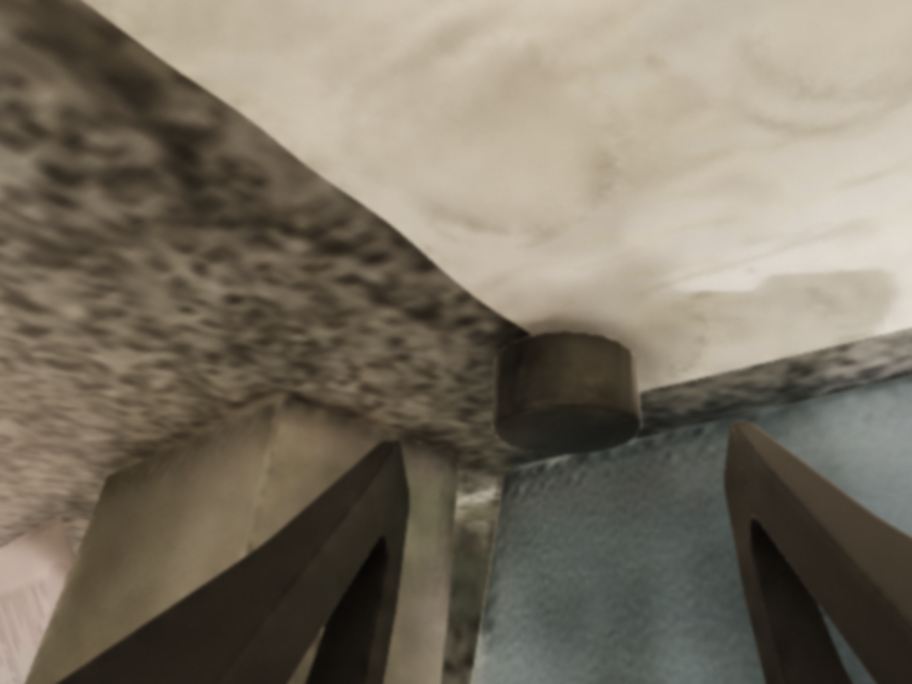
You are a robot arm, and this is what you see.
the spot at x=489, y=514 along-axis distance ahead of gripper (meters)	0.074
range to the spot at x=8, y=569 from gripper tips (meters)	0.232
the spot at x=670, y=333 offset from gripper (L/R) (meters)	0.018 right
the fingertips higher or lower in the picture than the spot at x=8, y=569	higher
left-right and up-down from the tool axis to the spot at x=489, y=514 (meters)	0.022 left / 0.095 down
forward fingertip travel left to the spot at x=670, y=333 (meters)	0.013
